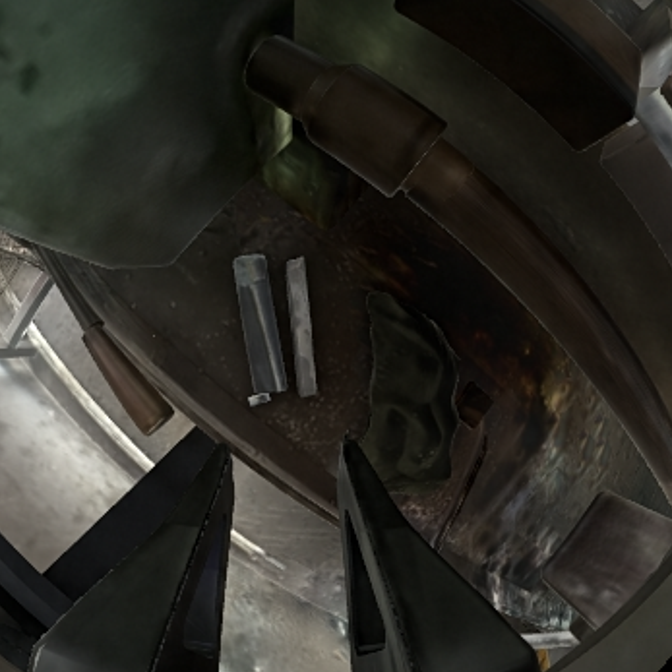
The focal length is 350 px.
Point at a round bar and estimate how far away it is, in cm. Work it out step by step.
Position in the image: (258, 281)
Opposite edges: (252, 254), (268, 400)
Span in the image = √((268 - 252)² + (400 - 254)²) = 147 px
Physical span ≈ 9.7 cm
Distance = focal length · physical span / span in the image = 350 · 9.7 / 147 = 23.1 cm
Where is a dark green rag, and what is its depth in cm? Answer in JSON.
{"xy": [405, 349], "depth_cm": 21.6}
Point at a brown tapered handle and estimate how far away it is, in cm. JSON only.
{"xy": [130, 394], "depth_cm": 11.9}
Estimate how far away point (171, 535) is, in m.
0.056
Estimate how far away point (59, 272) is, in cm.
13.0
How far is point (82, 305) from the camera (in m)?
0.128
